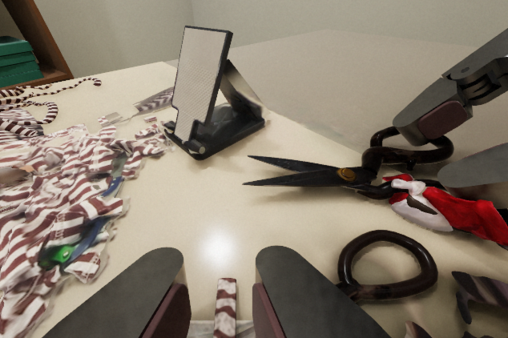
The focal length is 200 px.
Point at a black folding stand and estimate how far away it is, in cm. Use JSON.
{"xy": [207, 130], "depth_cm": 24.3}
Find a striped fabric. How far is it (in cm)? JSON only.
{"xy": [166, 94], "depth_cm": 34.3}
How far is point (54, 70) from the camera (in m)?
1.142
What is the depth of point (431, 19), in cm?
113.9
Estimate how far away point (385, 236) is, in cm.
14.1
